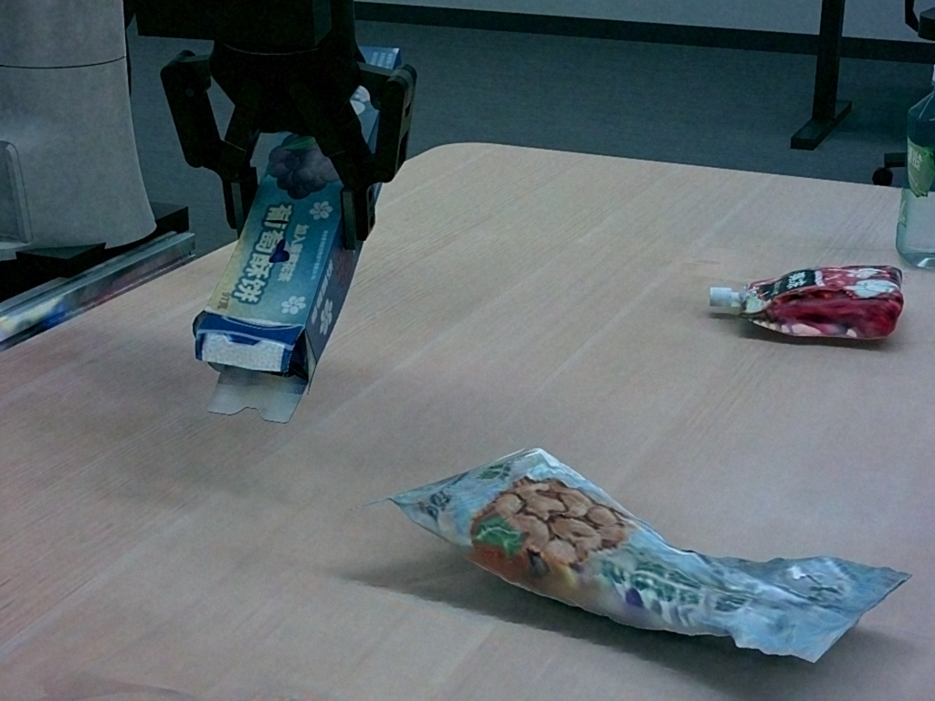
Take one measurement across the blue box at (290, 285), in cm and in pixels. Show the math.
Physical size ≈ 6.9 cm
Endpoints: (229, 261), (342, 307)
Size in the image = √((342 − 229)² + (307 − 261)²) = 122 px
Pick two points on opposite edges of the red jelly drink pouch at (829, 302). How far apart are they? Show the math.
Physical size ≈ 12.2 cm
Endpoints: (731, 302), (903, 302)
Size in the image = 903 − 731 = 172 px
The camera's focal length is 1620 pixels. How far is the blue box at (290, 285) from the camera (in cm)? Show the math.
Distance = focal length × physical size ÷ size in the image = 1620 × 6.9 ÷ 122 = 91.6 cm
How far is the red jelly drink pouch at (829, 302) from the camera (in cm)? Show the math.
Distance = focal length × physical size ÷ size in the image = 1620 × 12.2 ÷ 172 = 114.9 cm
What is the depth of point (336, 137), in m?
0.85
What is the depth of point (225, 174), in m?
0.89
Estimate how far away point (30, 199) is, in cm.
122.4
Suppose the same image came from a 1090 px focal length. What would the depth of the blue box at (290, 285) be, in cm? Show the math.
Distance = focal length × physical size ÷ size in the image = 1090 × 6.9 ÷ 122 = 61.6 cm
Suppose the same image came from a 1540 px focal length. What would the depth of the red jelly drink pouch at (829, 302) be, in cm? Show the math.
Distance = focal length × physical size ÷ size in the image = 1540 × 12.2 ÷ 172 = 109.2 cm
